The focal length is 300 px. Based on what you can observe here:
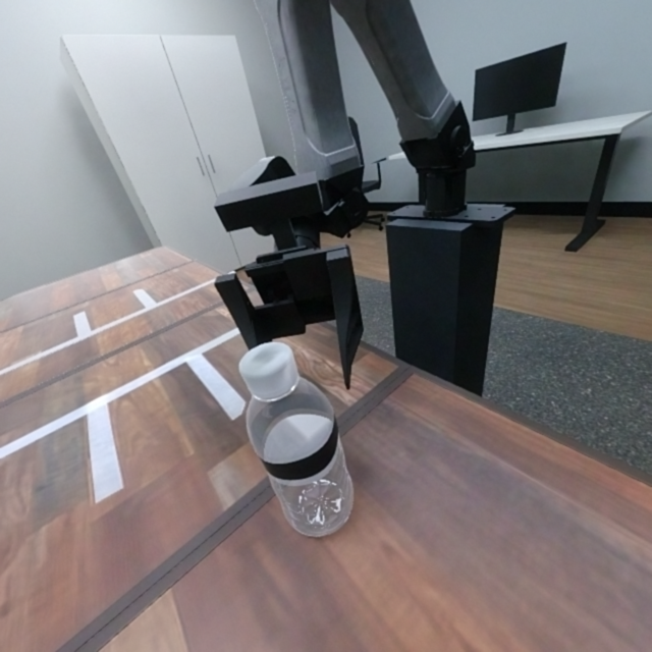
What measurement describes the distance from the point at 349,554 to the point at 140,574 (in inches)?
6.76

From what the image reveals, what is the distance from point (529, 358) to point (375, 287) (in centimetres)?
109.1

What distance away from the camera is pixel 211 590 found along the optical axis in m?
0.22

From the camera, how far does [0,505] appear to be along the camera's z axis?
323 millimetres

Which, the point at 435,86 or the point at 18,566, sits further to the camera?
the point at 435,86

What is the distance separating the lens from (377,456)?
11.38 inches

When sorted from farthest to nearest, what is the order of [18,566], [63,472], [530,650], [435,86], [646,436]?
[646,436]
[435,86]
[63,472]
[18,566]
[530,650]

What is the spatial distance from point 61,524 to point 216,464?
5.97 inches

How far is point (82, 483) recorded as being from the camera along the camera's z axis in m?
0.33

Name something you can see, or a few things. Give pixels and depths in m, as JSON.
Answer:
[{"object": "clear bottle", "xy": [299, 436], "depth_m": 0.179}]

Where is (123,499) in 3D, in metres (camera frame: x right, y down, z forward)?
(-0.204, 0.175, 0.301)

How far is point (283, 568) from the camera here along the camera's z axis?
22.6 centimetres

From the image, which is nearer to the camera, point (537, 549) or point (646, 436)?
point (537, 549)

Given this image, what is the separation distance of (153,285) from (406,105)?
0.80m

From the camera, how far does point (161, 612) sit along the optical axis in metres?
0.22

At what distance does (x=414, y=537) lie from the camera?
228 mm

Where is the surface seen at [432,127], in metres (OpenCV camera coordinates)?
(0.140, -0.260, 0.392)

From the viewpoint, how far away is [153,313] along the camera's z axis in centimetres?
69.9
